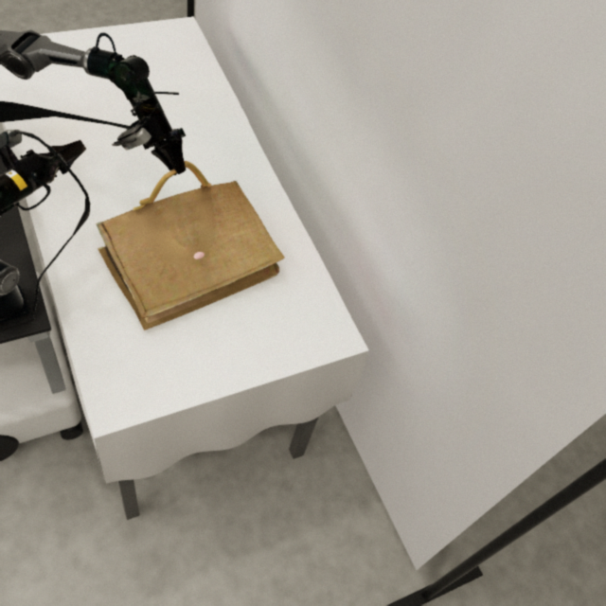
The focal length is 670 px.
**From where this photo was taken, how far away is the brown bag at (169,234)?**
1.61 m

**From where this photo was taken, how far away is the spot at pixel (156,240)?**
1.60 m

**From where this photo was taken, how far away is the spot at pixel (105,529)?**
2.01 m

